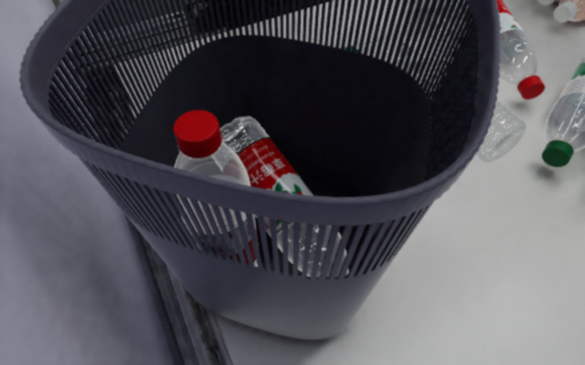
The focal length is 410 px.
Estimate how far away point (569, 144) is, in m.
0.52
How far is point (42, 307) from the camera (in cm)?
22.1
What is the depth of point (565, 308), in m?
0.44
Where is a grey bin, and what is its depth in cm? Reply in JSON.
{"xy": [377, 109], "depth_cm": 41.2}
